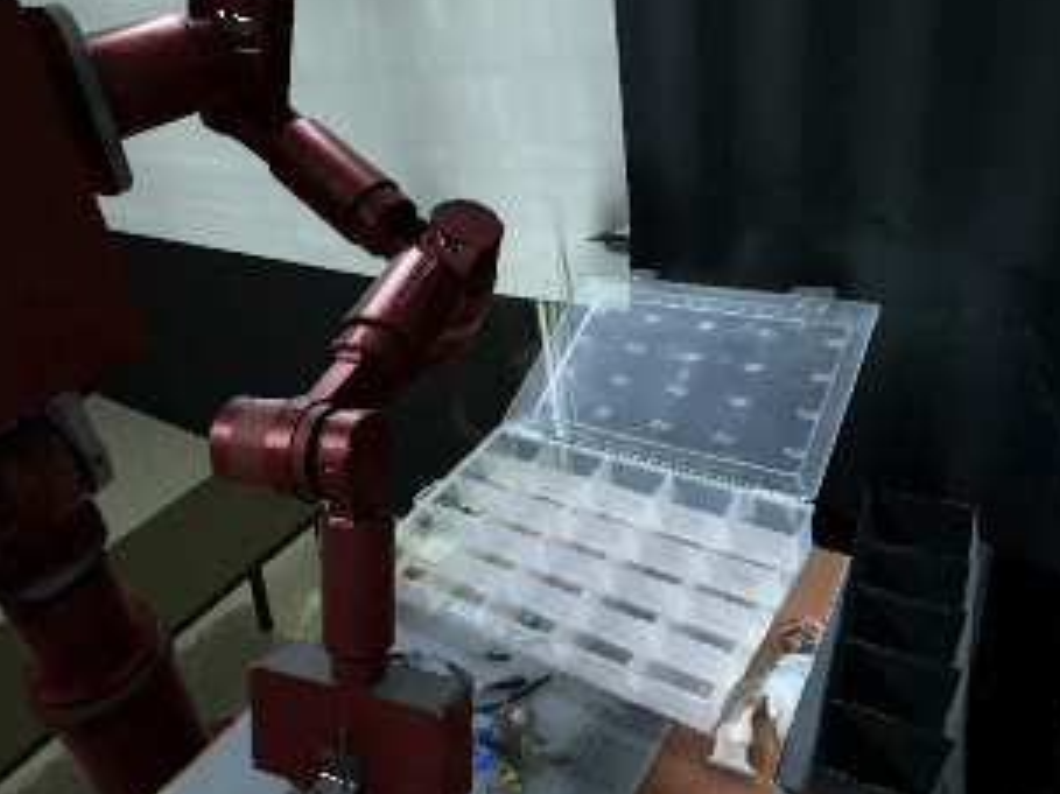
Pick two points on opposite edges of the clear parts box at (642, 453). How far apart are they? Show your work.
Real span: about 34.4 cm
Opposite edges: (514, 397), (811, 528)
Apparent span = sqrt((811 - 514)^2 + (528 - 397)^2) = 325 px
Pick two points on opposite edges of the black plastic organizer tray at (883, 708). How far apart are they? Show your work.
Real span: about 10.6 cm
Opposite edges: (812, 660), (968, 711)
Apparent span = sqrt((968 - 812)^2 + (711 - 660)^2) = 164 px
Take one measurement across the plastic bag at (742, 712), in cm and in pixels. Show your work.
Real span: about 7.3 cm
Opposite edges: (728, 769), (752, 678)
Apparent span = sqrt((752 - 728)^2 + (769 - 678)^2) = 94 px
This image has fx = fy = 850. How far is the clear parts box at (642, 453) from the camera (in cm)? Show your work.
Depth = focal length * real span / apparent span = 850 * 34.4 / 325 = 90.0 cm
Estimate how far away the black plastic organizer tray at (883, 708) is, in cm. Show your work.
Depth = focal length * real span / apparent span = 850 * 10.6 / 164 = 54.9 cm
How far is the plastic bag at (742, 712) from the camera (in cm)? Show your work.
Depth = focal length * real span / apparent span = 850 * 7.3 / 94 = 66.0 cm
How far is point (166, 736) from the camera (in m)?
0.882
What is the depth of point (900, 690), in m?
0.580
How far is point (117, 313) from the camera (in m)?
0.732
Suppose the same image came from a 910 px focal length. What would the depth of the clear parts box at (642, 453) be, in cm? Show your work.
Depth = focal length * real span / apparent span = 910 * 34.4 / 325 = 96.3 cm
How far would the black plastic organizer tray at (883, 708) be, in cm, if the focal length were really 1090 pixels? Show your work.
Depth = focal length * real span / apparent span = 1090 * 10.6 / 164 = 70.5 cm
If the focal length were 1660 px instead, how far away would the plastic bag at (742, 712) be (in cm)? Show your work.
Depth = focal length * real span / apparent span = 1660 * 7.3 / 94 = 128.9 cm
